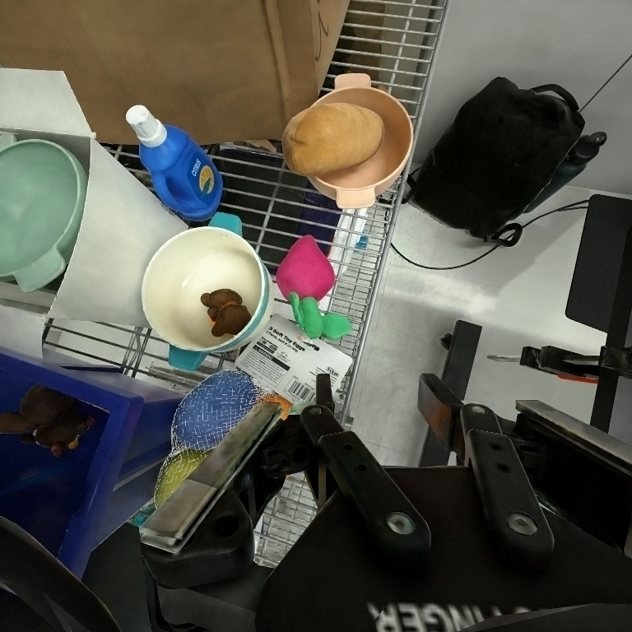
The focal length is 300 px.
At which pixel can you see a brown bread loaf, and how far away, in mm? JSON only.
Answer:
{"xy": [324, 150], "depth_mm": 271}

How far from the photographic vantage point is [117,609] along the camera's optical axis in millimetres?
228

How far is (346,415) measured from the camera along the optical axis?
1.030ft

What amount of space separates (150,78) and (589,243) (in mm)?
1318

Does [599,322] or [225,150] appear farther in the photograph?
[599,322]

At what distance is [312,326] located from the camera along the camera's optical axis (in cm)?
29.4

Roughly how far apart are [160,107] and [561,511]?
1.535ft

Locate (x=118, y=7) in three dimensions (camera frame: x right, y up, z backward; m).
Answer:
(-0.175, 0.273, -0.267)

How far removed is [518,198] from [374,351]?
61.7 centimetres

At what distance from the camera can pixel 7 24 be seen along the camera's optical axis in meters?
0.300

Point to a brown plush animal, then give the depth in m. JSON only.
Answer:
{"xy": [58, 415], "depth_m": 0.301}

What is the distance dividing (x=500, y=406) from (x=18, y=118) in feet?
3.964

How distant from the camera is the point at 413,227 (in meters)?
1.105

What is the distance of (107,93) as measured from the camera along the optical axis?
0.340m

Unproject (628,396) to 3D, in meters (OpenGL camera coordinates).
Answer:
(0.272, -0.070, -0.262)

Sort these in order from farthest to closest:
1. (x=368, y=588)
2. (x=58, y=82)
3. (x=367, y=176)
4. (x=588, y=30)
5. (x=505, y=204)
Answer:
(x=505, y=204), (x=588, y=30), (x=367, y=176), (x=58, y=82), (x=368, y=588)

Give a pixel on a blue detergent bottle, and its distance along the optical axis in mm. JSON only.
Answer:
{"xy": [197, 186], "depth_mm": 317}

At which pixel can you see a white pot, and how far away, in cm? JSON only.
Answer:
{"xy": [179, 266], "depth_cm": 34.2}

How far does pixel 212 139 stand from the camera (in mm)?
381

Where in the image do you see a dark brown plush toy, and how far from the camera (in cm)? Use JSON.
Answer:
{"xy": [220, 299], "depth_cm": 31.8}

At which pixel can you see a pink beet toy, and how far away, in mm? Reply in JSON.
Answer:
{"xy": [306, 274], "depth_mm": 301}

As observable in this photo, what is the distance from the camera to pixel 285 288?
307 mm

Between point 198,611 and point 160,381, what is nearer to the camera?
point 198,611
